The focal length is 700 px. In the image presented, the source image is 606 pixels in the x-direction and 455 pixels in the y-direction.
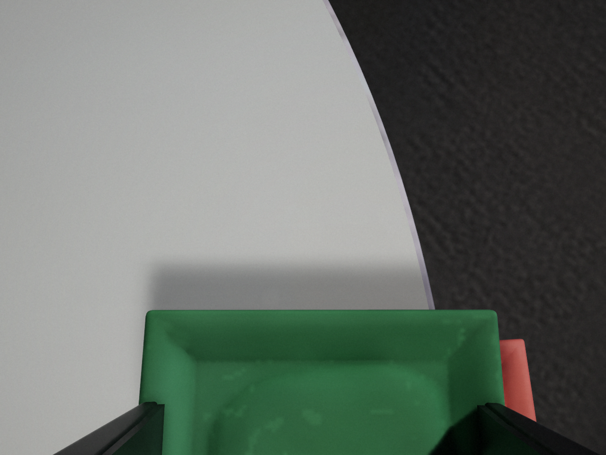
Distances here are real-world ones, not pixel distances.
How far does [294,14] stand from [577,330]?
82.4 centimetres

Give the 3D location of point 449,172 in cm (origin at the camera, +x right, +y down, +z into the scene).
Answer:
(21.9, -8.2, 104.6)

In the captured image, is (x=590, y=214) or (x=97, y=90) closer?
(x=97, y=90)

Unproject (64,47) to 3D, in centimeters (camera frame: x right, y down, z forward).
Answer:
(-9.6, -7.2, 28.1)

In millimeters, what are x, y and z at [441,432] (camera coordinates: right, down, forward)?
(20, 30, 104)

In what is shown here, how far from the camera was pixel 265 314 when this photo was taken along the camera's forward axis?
10.8 cm

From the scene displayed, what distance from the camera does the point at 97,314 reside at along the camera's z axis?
250 mm

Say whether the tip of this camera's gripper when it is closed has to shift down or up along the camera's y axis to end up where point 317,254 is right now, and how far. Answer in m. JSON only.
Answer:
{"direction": "up", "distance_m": 0.021}

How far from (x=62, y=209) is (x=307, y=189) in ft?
0.30

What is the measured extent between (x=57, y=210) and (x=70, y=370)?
0.195 feet

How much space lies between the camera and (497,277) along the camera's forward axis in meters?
1.00

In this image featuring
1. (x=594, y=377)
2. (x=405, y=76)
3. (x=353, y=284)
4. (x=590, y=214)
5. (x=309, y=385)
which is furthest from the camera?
(x=405, y=76)

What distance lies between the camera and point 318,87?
0.27 meters

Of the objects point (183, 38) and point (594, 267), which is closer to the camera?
point (183, 38)

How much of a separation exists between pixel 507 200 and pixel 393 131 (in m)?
0.20

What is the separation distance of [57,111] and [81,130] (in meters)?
0.01

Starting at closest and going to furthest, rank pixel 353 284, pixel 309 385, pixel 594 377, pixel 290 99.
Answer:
pixel 309 385
pixel 353 284
pixel 290 99
pixel 594 377

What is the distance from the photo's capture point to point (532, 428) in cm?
8.8

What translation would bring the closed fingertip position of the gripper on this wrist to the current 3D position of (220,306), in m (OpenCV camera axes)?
(-0.031, -0.002, 0.136)

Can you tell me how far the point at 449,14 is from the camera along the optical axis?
112.2 centimetres

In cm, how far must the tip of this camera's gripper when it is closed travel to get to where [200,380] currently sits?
1.9

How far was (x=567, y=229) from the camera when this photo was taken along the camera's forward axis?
1015 mm

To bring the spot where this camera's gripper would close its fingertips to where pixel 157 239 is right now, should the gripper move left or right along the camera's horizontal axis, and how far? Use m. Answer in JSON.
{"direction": "left", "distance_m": 0.055}

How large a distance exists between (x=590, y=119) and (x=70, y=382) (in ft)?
3.26

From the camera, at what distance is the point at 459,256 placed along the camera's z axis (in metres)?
1.01

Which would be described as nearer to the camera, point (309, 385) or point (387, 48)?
point (309, 385)

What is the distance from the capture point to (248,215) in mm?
259
